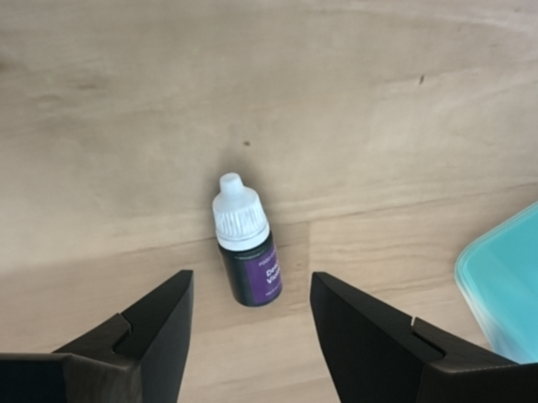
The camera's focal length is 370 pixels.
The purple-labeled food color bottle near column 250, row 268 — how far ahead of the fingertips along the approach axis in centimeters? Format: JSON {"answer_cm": 0.9}
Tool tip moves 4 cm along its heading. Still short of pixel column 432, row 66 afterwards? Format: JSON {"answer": false}
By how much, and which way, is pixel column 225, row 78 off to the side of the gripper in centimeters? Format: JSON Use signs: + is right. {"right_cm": -0.8}
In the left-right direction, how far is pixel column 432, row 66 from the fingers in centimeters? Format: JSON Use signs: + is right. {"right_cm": 5.6}
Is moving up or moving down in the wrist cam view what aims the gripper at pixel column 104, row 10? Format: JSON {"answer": "up"}
